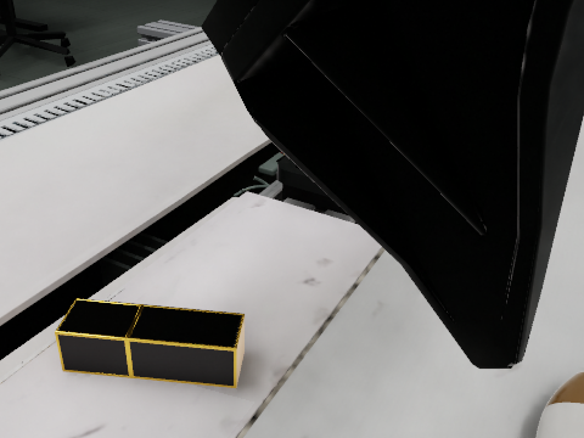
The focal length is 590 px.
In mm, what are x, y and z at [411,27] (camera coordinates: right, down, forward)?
(20, -31, 96)

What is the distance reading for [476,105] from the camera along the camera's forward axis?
9.4 cm

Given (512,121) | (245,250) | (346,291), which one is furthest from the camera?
(245,250)

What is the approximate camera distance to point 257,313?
0.287 m

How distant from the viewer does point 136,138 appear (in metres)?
0.459

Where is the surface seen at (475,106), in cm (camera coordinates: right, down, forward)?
(2.9, -1.8, 9.4)

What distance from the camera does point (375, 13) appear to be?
10.1 centimetres

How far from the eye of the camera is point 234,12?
10.3 cm

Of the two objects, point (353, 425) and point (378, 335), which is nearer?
point (353, 425)

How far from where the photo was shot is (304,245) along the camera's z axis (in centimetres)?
34.1

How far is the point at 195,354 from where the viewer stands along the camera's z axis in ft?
0.779

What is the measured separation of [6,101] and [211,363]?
0.398m

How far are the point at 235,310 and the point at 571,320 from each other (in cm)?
16.8

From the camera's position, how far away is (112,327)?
241mm

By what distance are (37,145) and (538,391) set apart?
1.219 ft

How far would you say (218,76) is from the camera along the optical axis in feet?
1.972

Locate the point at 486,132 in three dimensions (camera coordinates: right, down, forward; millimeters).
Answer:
(31, -14, 95)

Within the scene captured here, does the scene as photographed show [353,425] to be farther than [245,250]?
No

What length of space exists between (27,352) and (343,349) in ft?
0.472

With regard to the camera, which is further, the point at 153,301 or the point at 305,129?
the point at 153,301

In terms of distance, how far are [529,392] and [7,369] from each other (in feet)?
0.744

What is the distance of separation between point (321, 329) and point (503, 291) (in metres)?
0.180

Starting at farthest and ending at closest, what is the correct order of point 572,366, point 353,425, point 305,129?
point 572,366, point 353,425, point 305,129
